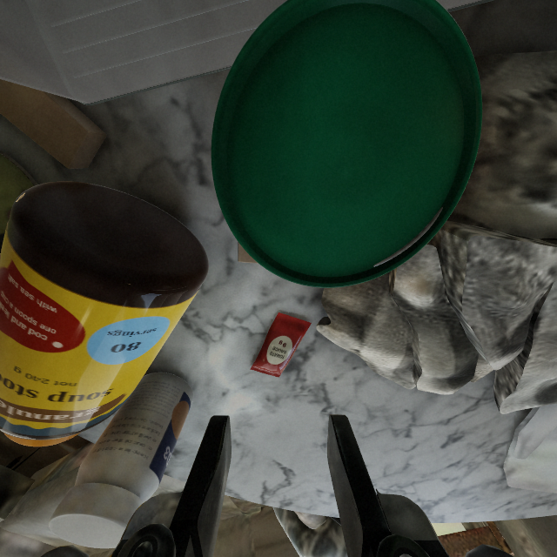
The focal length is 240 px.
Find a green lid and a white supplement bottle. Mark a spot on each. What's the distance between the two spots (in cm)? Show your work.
Green lid: pixel (384, 135), depth ≈ 7.4 cm
White supplement bottle: pixel (132, 453), depth ≈ 15.4 cm
Offset in the image plane ≈ 20.2 cm
Depth offset = 15.4 - 7.4 = 8.0 cm
Straight-line distance = √(offset in the image plane² + depth offset²) = √(20.2² + 8.0²) = 21.7 cm
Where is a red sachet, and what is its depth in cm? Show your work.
Location: (289, 331)
Edges: (265, 338), (294, 353)
Apparent span = √((294 - 265)² + (353 - 338)²) = 33 px
Physical span ≈ 2.6 cm
Depth = focal length · physical span / apparent span = 240 · 2.6 / 33 = 18.9 cm
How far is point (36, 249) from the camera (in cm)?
8.1
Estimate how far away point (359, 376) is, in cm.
21.1
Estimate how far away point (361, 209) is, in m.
0.085
